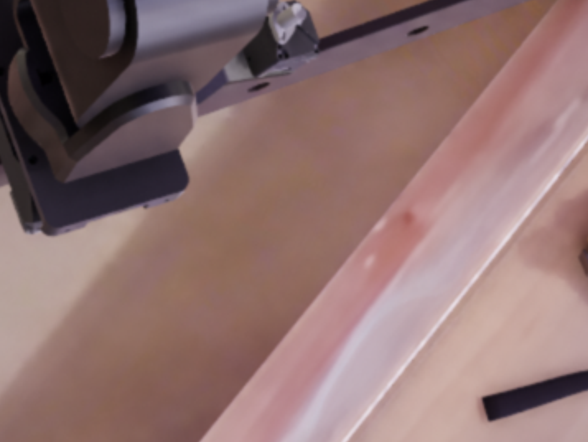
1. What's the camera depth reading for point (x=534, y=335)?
About 192cm
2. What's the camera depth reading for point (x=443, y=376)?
About 191cm
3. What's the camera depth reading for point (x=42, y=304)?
About 194cm
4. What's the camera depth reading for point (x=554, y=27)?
About 190cm
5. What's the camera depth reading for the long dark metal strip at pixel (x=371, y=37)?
About 185cm
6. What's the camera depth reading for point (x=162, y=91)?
About 165cm
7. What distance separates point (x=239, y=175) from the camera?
About 196cm
